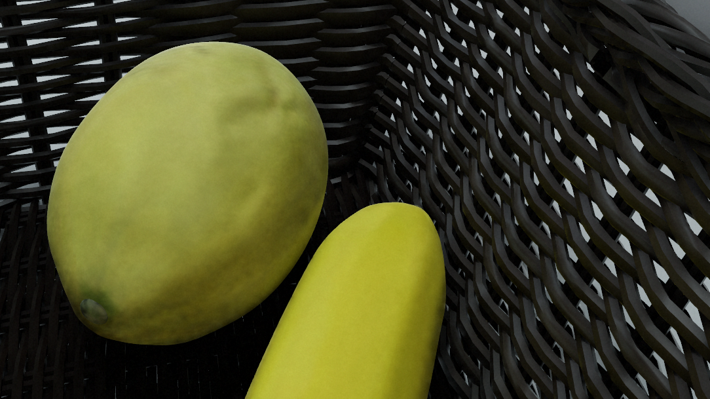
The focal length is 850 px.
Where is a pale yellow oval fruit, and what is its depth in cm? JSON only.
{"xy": [168, 266], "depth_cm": 17.2}
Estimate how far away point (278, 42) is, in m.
0.247
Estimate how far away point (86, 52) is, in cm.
23.9
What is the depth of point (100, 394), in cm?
19.8
